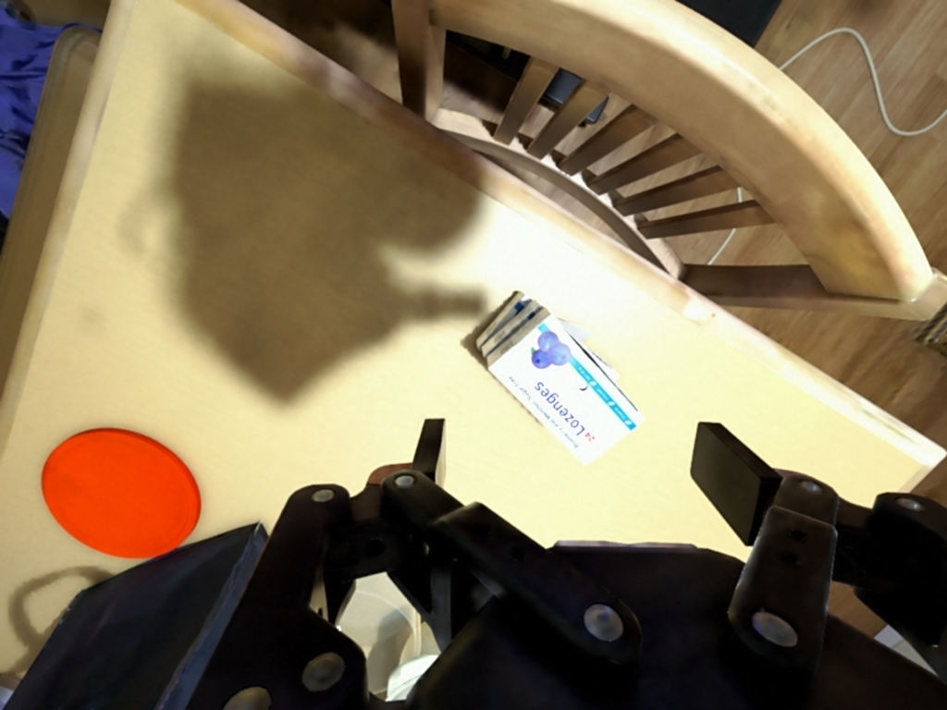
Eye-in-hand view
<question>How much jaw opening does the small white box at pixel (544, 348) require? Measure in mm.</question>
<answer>about 70 millimeters</answer>
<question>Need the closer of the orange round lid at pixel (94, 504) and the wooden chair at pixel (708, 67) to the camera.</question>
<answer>the wooden chair</answer>
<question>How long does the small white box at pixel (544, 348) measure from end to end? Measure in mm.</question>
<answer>about 123 millimeters</answer>
